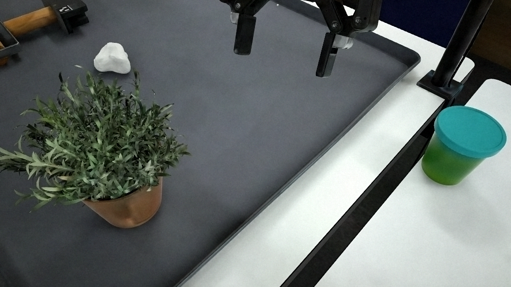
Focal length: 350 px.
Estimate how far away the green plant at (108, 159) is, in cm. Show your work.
Physical span ≈ 14.3 cm
Edge pixels: (30, 108), (161, 194)
Span in the image = √((161 - 30)² + (194 - 108)²) = 157 px
Depth = focal length × physical span / span in the image = 350 × 14.3 / 157 = 31.9 cm
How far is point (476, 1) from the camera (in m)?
0.436
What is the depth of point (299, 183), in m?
0.419
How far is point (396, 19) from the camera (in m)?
1.811
